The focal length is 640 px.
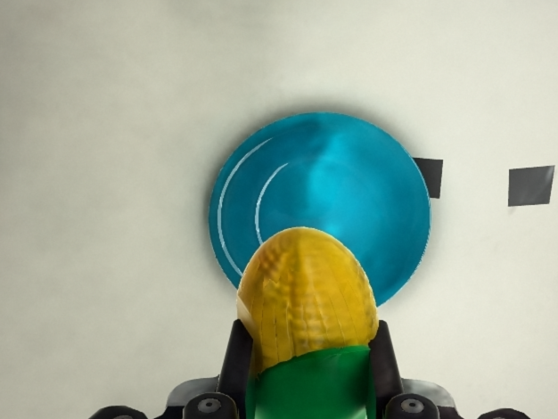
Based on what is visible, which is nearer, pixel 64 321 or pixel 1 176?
pixel 1 176

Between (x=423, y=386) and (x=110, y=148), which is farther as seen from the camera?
(x=110, y=148)

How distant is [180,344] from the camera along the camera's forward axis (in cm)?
31.9

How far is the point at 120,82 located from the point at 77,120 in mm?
26

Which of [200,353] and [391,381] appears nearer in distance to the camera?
[391,381]

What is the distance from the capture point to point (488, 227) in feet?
0.960

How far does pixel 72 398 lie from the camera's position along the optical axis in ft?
1.087

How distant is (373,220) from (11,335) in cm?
18.5

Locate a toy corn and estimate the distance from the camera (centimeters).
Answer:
[320,406], 17.0 centimeters

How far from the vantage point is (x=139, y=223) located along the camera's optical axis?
11.71 inches

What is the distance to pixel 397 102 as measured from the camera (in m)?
0.274

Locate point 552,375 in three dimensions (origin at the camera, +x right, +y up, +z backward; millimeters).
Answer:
(137, -83, -318)

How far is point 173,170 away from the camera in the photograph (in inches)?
11.35

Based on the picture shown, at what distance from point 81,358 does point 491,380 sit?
205 millimetres

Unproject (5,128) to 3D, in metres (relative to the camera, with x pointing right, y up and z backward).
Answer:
(-0.119, 0.035, -0.284)

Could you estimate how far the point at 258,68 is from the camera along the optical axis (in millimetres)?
272

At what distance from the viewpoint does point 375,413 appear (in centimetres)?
15.1

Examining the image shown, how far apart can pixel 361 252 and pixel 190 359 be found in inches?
4.02
